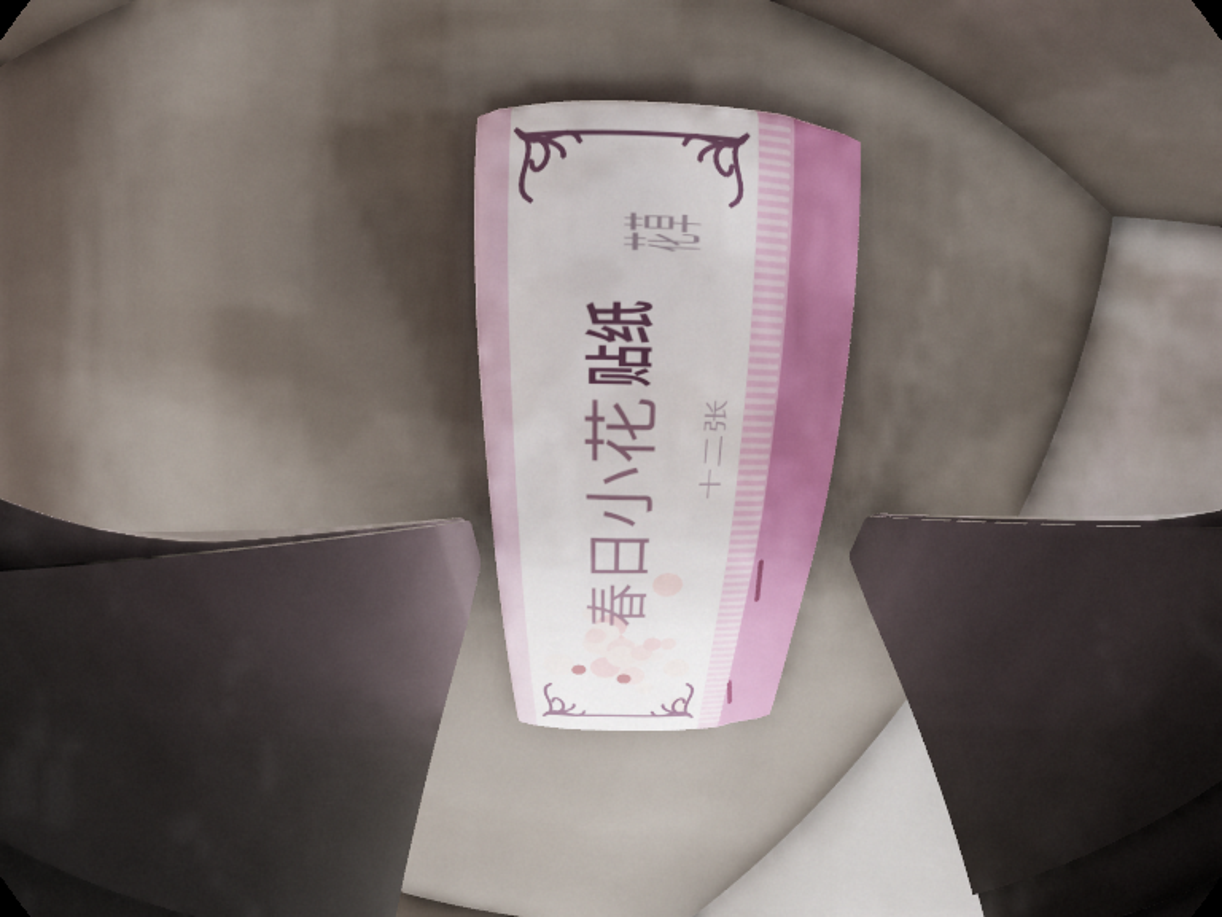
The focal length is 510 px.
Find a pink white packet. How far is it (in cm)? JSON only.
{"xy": [737, 274], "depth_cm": 7.6}
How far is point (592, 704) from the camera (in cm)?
11.1
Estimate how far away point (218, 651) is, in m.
0.026
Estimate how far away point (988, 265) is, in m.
0.079
